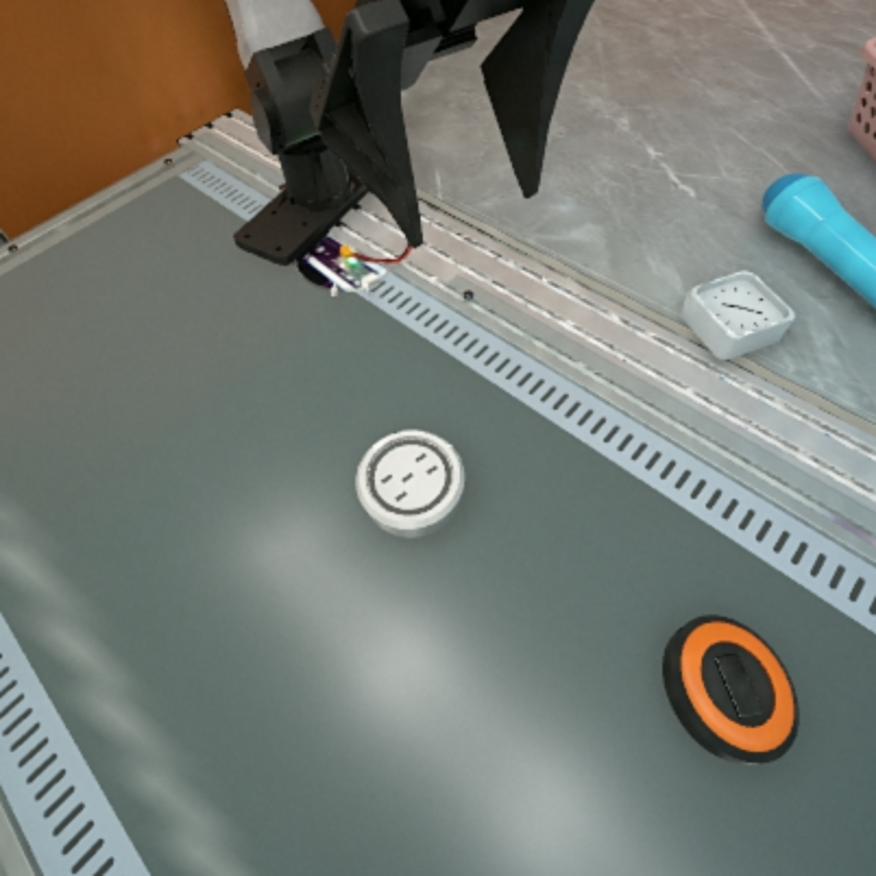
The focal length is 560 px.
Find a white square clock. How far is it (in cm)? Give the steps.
Location: (761, 317)
Opposite edges: (704, 283), (766, 346)
Size in the image = sqrt((766 - 704)^2 + (346 - 283)^2) = 88 px
Physical size ≈ 6.6 cm
Depth = focal length * physical size / size in the image = 560 * 6.6 / 88 = 42.0 cm
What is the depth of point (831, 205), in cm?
45.4
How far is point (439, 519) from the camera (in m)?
0.35
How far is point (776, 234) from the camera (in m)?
0.50
